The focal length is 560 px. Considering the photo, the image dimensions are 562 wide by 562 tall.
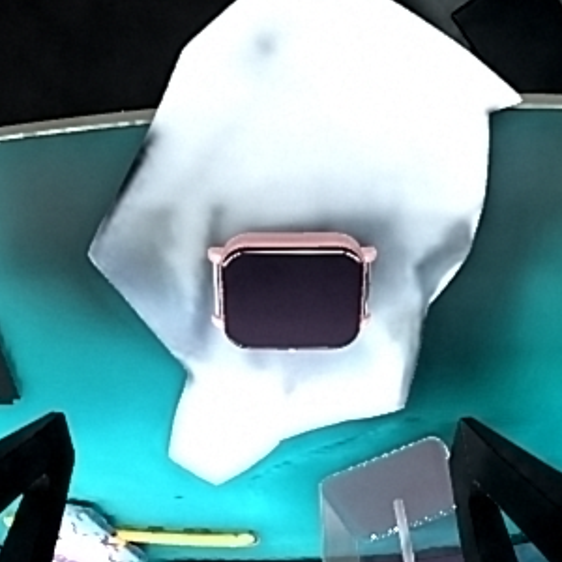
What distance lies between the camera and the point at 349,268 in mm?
172

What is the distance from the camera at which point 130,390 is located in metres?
0.217

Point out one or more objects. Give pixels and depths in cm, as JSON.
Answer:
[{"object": "pink watch case", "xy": [326, 304], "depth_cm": 17.7}, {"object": "white cloth", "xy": [328, 126], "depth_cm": 16.5}]

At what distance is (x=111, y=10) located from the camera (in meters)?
0.813

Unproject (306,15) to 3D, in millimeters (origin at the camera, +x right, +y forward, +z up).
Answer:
(8, 151, 78)

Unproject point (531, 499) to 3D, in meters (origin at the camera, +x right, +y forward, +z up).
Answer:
(0.039, 0.077, -0.035)

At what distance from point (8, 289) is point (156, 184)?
0.258ft

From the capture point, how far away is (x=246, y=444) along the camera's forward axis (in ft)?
0.714

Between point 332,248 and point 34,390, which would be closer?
point 332,248

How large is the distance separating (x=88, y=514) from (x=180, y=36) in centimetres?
78.7

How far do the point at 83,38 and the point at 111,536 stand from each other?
0.832 meters

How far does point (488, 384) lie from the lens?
8.45 inches

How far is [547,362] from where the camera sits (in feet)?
0.690

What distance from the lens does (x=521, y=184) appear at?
177mm

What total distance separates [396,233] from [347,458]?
106mm

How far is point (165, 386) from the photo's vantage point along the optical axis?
21.6cm
